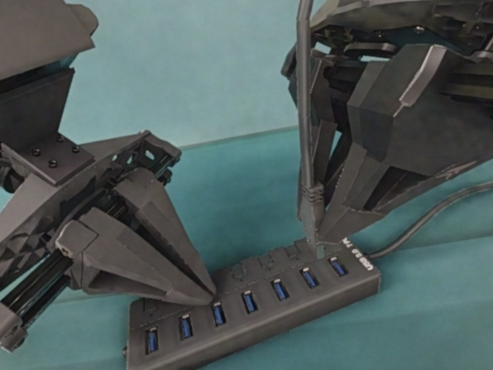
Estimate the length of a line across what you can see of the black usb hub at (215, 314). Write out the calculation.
True size ~ 16.6 cm
Edge pixels: (122, 353), (364, 252)
Size in the image = sqrt((364 - 122)**2 + (353 - 252)**2) = 262 px
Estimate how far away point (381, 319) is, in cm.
17.0
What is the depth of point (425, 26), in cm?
11.5
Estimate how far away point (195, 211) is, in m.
0.292
